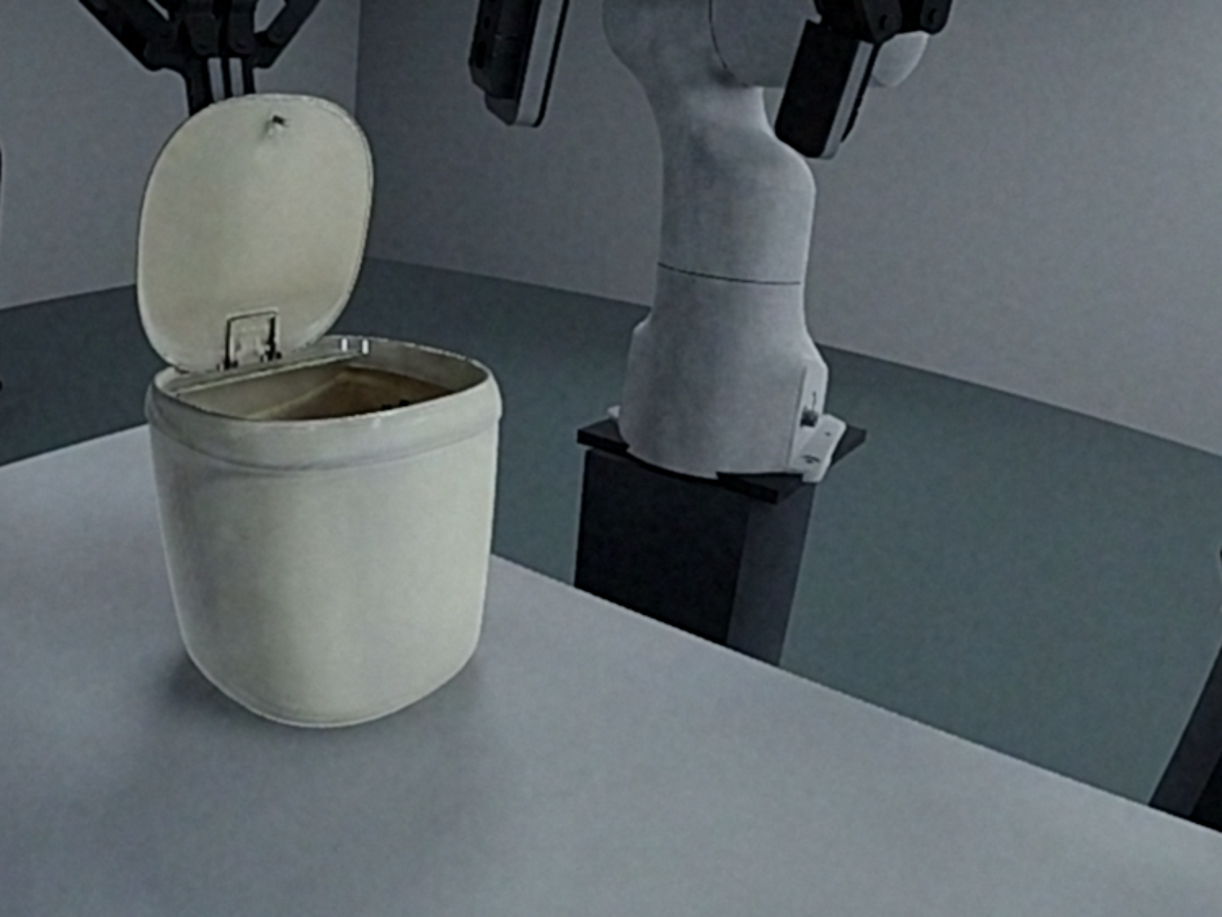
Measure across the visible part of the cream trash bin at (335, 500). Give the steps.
Real size ≈ 13.3 cm
Edges: (148, 428), (495, 384)
Size in pixels = √((495 − 148)² + (428 − 384)²) = 350 px
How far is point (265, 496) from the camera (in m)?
0.284
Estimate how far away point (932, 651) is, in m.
1.953
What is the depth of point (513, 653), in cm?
40.4
